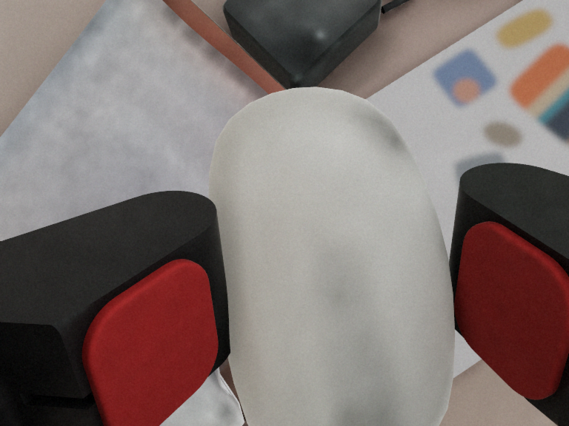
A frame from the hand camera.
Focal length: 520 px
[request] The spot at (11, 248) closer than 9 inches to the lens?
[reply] yes
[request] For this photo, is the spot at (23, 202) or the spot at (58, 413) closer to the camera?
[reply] spot at (58, 413)
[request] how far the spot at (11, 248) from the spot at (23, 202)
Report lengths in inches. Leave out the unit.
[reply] 7.5
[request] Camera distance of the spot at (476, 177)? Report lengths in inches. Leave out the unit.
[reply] 4.8
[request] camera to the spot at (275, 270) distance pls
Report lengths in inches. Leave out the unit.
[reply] 4.7
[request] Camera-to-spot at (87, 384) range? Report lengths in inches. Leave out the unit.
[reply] 3.7
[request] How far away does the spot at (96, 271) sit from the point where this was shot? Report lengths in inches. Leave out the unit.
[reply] 3.8
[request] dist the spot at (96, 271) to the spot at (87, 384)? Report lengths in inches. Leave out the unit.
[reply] 0.8
